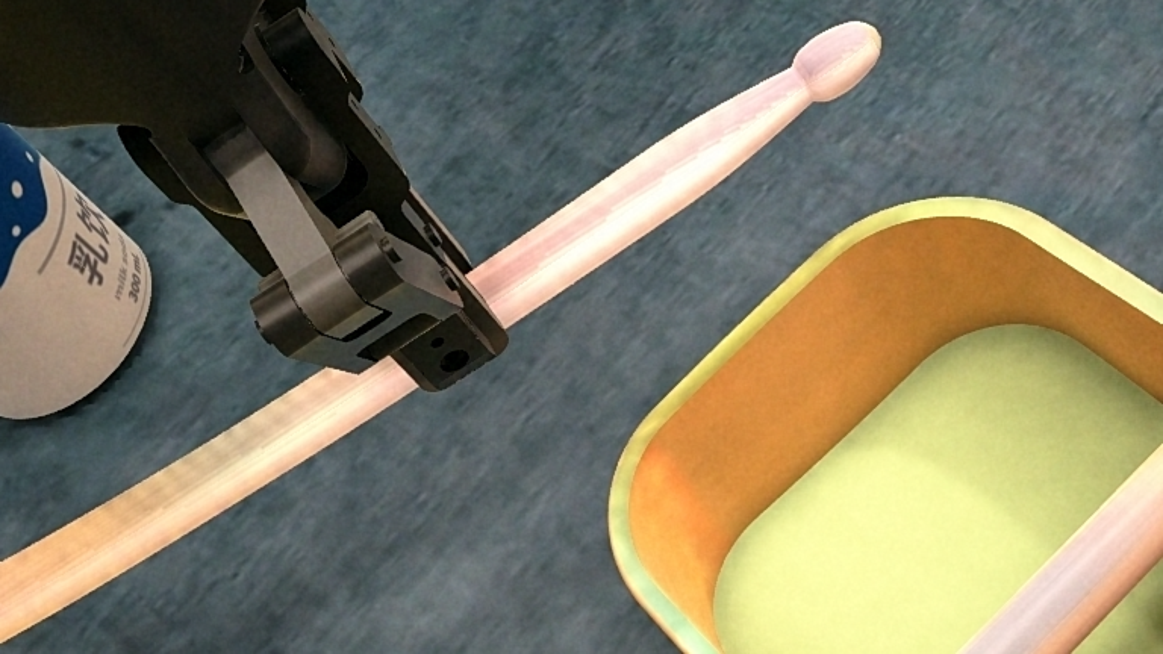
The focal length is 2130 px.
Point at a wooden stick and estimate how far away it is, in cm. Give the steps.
Position in the image: (218, 480)
Opposite edges: (177, 460), (211, 517)
Span in the image = √((211 − 177)² + (517 − 460)²) = 66 px
True span ≈ 1.4 cm
Distance = focal length × true span ÷ span in the image = 2130 × 1.4 ÷ 66 = 45.2 cm
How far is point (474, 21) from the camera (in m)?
0.64
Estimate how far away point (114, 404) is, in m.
0.62
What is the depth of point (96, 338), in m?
0.61
